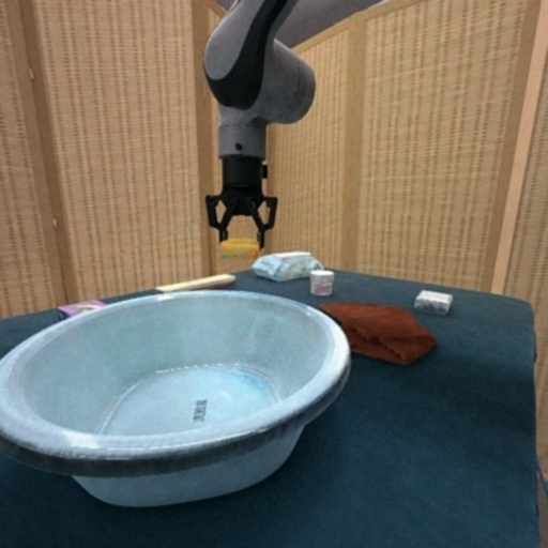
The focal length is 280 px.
* **the light blue basin at (212,391) depth from viewpoint (millimetres):** 291
* **the reddish-brown cloth at (375,338) observed depth (millimetres):** 396
* **the yellow sponge at (231,249) z distance from camera (millimetres):** 511
